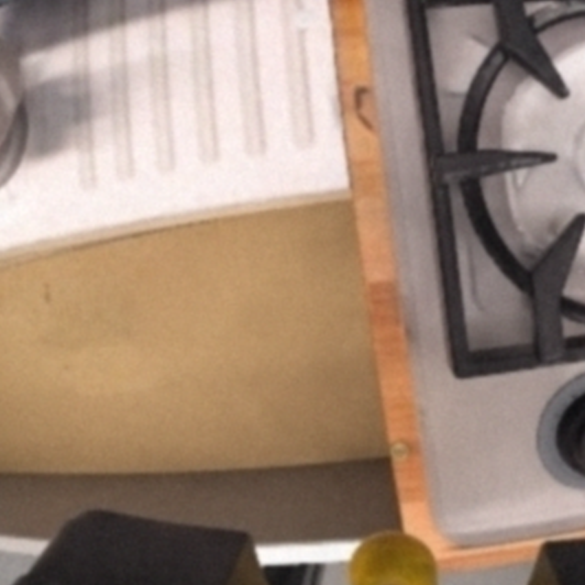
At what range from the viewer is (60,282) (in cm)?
33.7

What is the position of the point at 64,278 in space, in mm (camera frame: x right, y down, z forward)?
(-147, -9, 336)

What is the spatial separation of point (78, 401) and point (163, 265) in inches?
4.48

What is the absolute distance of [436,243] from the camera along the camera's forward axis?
17.6cm

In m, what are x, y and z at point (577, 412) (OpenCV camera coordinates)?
(0.101, 0.044, 0.177)

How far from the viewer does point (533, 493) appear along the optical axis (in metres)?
0.193

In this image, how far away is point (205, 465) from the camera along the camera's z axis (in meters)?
0.334

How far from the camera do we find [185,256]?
316mm

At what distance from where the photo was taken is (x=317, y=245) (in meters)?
0.299

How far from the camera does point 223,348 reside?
0.319 meters

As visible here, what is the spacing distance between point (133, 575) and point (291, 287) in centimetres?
26.4

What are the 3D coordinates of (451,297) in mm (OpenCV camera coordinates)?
(52, 2, 175)

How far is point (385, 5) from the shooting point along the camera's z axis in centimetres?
17.9

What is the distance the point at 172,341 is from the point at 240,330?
0.044 metres

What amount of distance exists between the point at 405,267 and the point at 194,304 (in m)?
0.161

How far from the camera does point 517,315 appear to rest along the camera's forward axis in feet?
0.606
